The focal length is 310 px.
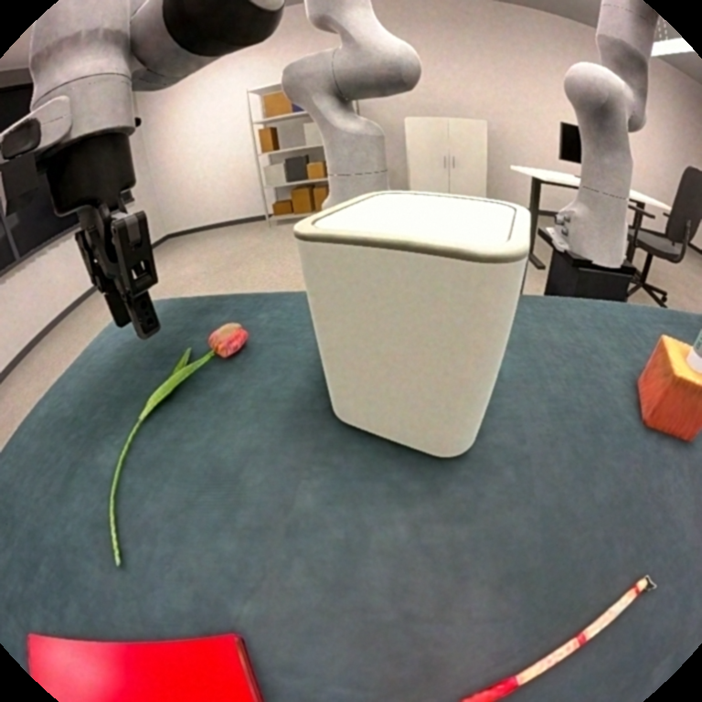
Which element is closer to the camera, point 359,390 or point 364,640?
point 364,640

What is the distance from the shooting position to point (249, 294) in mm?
479

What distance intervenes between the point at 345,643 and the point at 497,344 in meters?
0.19

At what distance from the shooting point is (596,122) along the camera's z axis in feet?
1.03

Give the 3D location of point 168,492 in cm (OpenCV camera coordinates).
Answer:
(-15.1, 11.7, 21.2)

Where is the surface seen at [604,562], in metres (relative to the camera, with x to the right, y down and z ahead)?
(0.172, 0.144, 0.129)

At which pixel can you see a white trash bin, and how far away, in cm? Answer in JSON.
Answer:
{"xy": [436, 277], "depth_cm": 13.9}

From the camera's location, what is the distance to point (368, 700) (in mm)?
94

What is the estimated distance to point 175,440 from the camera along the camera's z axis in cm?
25.7

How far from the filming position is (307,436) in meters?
0.25

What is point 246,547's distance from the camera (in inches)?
6.99

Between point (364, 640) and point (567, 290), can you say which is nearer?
point (364, 640)

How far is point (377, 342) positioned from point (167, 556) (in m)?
0.21

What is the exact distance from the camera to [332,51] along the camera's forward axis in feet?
1.14

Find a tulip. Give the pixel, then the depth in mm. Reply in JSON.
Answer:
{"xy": [228, 338], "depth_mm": 336}

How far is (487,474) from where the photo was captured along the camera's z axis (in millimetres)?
206

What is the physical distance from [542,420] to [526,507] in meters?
0.09

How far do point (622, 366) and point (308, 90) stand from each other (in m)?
0.61

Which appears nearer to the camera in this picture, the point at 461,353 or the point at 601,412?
the point at 461,353
